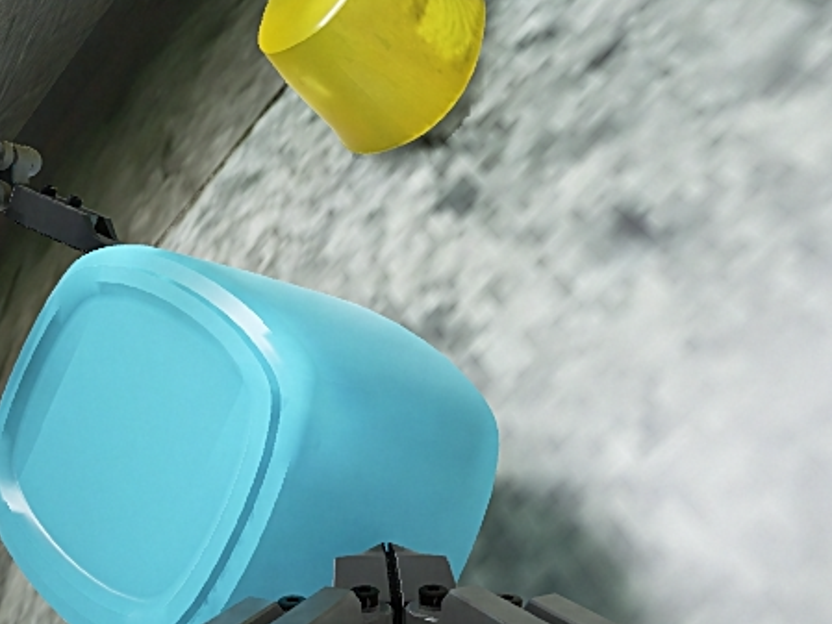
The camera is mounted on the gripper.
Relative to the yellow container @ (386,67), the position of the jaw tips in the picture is lower.
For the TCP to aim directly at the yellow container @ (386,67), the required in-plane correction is 8 millimeters to the right and 165 millimeters up.
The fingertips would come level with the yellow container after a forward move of 205 millimeters.
